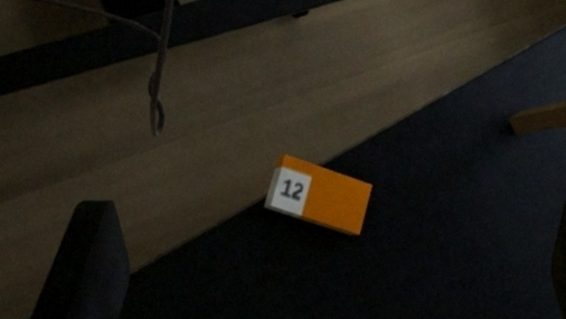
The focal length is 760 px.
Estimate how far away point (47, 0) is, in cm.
78.3
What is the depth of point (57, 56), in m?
0.961
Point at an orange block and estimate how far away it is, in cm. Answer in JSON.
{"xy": [330, 206], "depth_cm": 74.1}
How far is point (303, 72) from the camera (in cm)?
121.8
